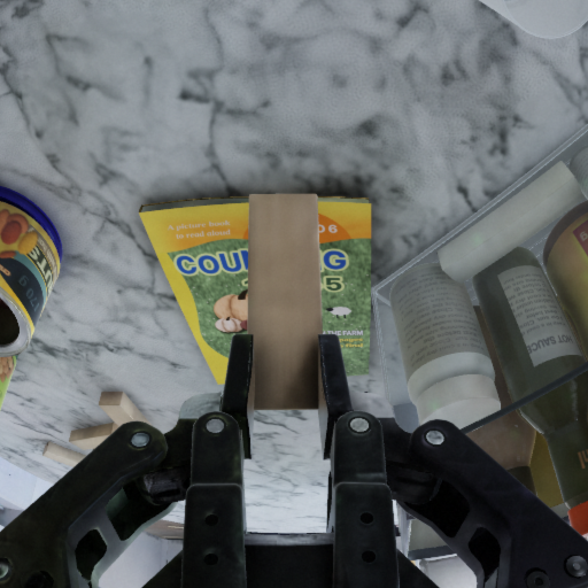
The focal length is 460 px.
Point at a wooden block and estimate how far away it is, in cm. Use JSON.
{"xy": [292, 304], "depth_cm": 15.3}
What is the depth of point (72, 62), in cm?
20.0
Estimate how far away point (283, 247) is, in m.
0.159
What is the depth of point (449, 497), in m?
0.106
